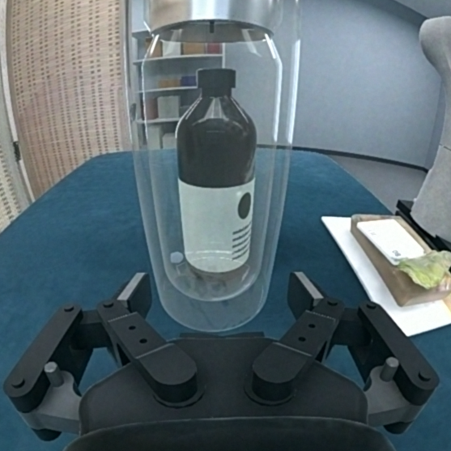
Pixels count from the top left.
Give me the in-plane correction for aiming the gripper at pixel (369, 219). Roughly 20.0 centimeters right and 2.0 centimeters up.
From the jaws, how far left or right is the food package at (405, 260)? Something like 19.2 centimeters right.
How far is the food package at (405, 260) in front of your fingers, counting only the gripper's forward direction? Approximately 5.0 centimeters.
